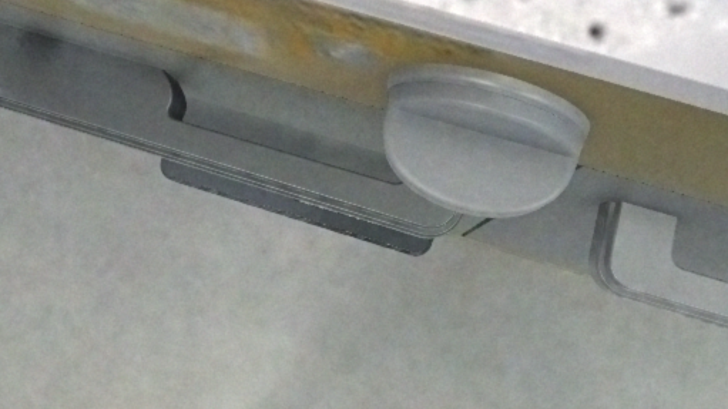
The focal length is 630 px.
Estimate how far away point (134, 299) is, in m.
0.731
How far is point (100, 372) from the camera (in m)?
0.728
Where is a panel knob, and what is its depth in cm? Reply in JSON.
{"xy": [499, 175], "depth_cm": 16.1}
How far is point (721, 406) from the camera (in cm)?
67.7
